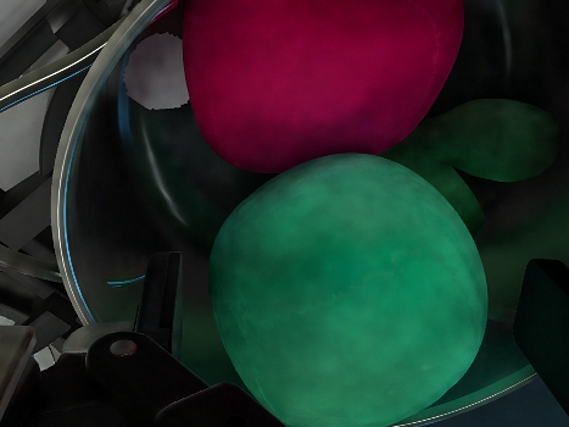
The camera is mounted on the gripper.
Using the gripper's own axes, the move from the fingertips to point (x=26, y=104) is 86 millimeters to the left, 29 millimeters up and 54 millimeters forward.
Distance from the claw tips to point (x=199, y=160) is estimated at 54 millimeters.
